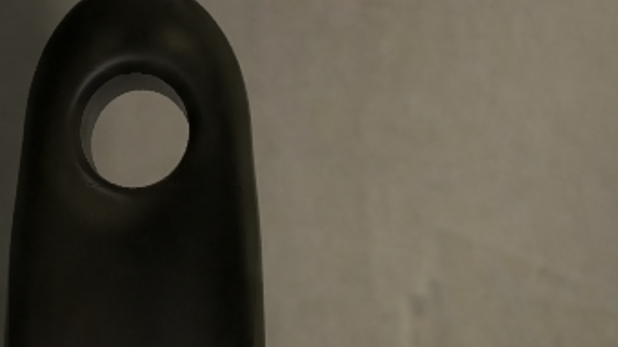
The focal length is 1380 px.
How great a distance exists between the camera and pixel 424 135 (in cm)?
31.1

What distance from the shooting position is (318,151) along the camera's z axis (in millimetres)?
308

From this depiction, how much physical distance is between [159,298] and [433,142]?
151mm

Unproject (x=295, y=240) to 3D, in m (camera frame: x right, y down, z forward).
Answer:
(-0.003, 0.014, 0.297)

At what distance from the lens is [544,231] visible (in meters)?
0.301

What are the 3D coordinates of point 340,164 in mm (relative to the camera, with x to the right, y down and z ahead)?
(7, -2, 307)

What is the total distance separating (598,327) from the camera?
0.292 metres

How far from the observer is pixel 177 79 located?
177 mm

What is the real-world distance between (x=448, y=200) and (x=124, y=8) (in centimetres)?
14.0

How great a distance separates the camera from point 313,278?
11.55 inches

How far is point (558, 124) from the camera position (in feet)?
1.031

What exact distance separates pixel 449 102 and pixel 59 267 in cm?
16.1

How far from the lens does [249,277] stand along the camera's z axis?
0.175 m

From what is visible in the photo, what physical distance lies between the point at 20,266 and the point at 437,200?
14.6 centimetres

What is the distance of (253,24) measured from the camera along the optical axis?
0.323 m

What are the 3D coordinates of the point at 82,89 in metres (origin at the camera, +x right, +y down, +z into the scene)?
(-0.029, -0.011, 0.176)
